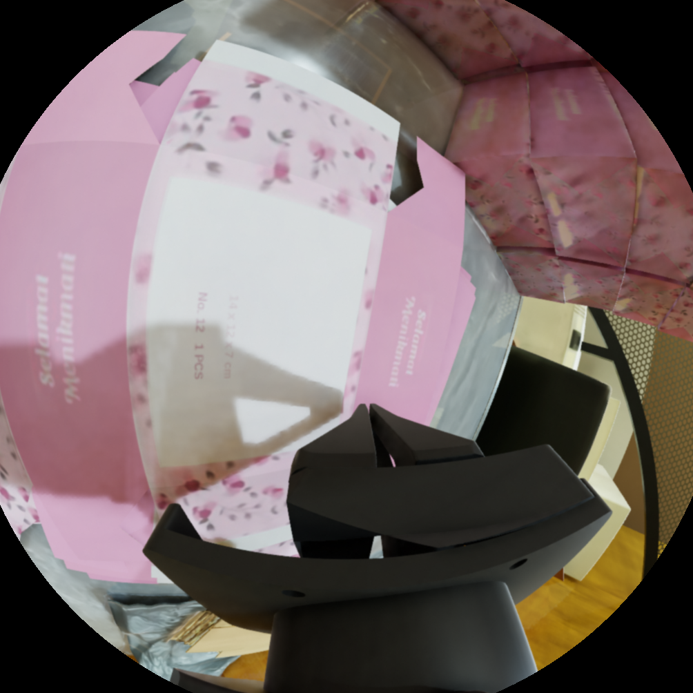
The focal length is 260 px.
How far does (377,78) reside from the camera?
0.349ft

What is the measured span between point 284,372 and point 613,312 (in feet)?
1.23

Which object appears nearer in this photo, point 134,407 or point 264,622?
point 264,622

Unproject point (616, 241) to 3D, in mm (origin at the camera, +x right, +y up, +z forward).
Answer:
(206, 79, 111)

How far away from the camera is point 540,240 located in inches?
7.12

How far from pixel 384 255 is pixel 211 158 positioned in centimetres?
9.5

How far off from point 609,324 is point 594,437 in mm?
553

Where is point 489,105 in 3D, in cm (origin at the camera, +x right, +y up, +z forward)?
(12.0, 20.2, 12.9)

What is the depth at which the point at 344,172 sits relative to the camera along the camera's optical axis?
105 mm

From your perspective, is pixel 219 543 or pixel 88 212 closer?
pixel 88 212

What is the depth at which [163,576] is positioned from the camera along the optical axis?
92 millimetres

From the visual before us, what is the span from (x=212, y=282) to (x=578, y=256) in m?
0.27

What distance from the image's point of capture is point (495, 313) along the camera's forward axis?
266mm

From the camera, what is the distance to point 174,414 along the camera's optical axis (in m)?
0.09

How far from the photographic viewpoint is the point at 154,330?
77mm

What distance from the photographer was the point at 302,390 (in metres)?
0.12

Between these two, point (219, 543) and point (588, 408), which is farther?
point (588, 408)
